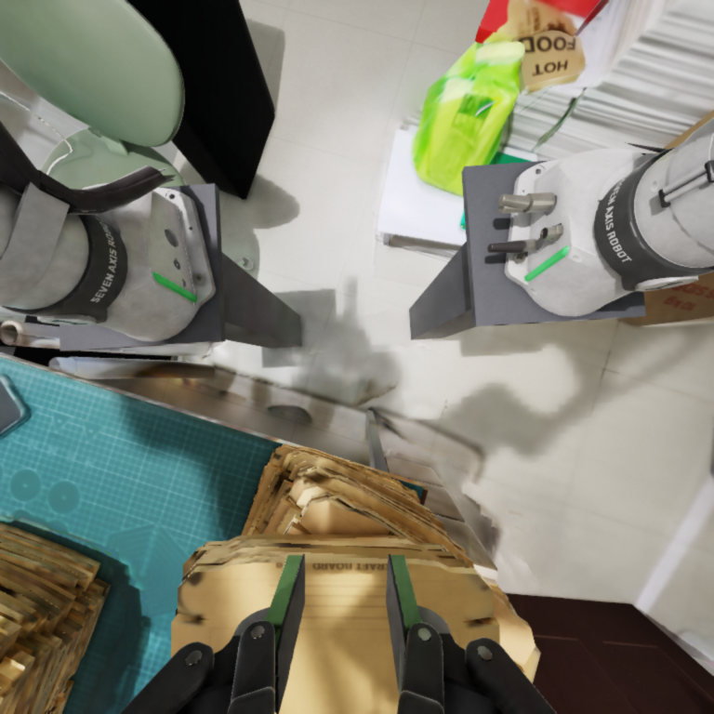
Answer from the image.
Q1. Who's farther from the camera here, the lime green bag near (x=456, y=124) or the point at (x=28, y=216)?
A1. the lime green bag near (x=456, y=124)

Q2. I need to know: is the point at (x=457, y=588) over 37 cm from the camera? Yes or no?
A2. no

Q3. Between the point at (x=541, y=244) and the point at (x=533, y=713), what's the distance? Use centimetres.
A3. 45.6 cm

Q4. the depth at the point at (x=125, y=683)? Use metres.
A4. 0.369 m

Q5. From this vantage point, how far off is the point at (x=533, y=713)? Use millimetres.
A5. 70 mm

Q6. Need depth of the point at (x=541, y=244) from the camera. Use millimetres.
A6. 374 mm

